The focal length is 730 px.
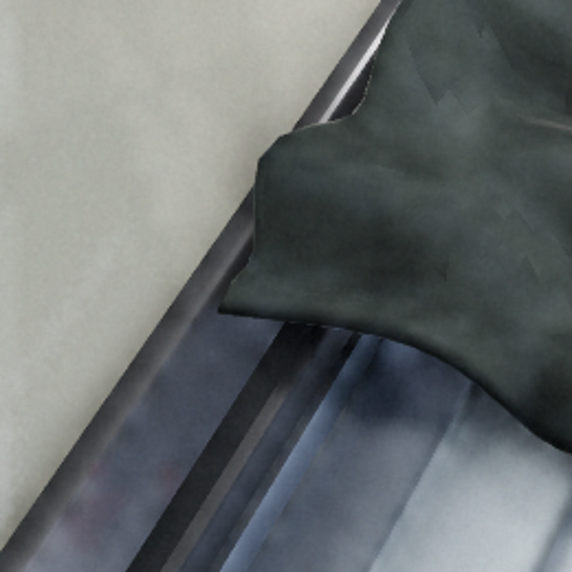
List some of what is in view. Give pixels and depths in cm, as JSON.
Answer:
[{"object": "rag", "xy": [564, 207], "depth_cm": 11.8}]

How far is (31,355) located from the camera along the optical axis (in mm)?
117

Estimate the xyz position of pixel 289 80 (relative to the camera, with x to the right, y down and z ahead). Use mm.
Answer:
(1, -37, 130)

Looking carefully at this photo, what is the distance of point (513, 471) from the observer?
0.416 ft

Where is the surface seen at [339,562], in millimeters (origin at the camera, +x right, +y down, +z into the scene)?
(11, 51, 140)

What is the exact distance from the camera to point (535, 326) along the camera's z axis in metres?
0.117

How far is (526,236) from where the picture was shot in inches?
4.72

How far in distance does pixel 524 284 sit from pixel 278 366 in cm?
5.1

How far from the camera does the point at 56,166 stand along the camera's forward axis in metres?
0.110

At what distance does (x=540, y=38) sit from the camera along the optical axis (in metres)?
0.125

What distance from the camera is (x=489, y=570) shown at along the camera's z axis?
12.2 cm

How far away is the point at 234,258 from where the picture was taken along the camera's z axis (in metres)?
0.128
